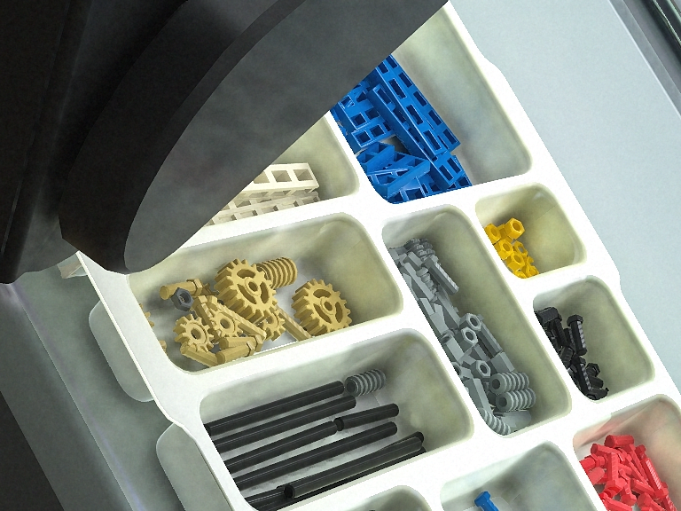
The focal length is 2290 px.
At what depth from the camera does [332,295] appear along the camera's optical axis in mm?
790

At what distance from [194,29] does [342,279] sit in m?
0.323

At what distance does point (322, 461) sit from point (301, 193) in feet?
0.342

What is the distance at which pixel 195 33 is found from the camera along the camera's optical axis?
47.8 centimetres

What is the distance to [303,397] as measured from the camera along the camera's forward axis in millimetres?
755

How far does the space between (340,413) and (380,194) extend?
0.348 feet

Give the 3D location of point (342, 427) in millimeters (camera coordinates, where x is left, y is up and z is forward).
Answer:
(-1, -57, 762)

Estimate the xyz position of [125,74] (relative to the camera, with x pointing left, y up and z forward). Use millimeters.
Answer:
(45, 38, 477)

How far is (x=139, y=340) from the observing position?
683 millimetres

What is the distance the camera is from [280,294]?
782mm

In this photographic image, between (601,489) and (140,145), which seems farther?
(601,489)

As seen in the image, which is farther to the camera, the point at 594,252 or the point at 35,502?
the point at 35,502

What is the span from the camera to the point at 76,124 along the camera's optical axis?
1.588 feet

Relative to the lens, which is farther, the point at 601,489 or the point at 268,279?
the point at 601,489

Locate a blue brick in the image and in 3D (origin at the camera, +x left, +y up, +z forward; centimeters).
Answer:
[447,172], at (-4.1, 3.2, 87.7)

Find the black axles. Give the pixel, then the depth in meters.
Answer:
(315, 483), 0.726 meters

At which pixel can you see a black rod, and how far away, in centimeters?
(370, 435), 76.8 centimeters

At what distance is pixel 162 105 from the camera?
475mm

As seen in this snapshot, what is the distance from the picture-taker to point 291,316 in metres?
0.780

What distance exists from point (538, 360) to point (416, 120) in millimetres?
112
